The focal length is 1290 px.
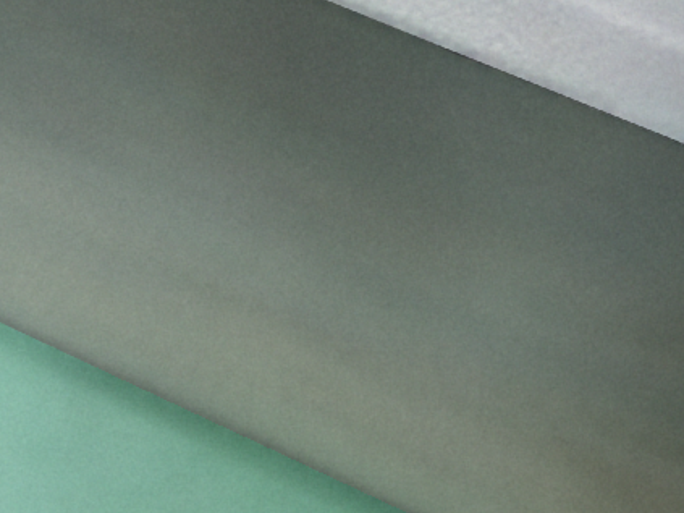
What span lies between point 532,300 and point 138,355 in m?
0.128

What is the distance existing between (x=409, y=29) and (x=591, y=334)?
61mm

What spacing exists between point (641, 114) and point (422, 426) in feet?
0.384

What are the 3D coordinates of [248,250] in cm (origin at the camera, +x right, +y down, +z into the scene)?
(-1.5, -0.1, 21.0)

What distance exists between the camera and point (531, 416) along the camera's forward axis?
0.218 m

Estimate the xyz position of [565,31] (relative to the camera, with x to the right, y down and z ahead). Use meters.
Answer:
(0.024, -0.024, 0.143)

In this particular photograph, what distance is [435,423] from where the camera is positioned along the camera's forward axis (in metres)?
0.240

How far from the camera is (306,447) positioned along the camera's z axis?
290 mm

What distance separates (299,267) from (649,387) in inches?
2.24

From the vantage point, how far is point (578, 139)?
14.5 cm

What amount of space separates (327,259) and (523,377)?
0.037m

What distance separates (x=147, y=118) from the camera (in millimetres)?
186

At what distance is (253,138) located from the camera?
177 mm

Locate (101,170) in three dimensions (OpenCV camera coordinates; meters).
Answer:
(-0.039, -0.014, 0.208)

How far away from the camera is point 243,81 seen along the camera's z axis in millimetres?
165

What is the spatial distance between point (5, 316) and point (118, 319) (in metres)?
0.050

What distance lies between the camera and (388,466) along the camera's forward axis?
27.6cm

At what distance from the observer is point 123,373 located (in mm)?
304
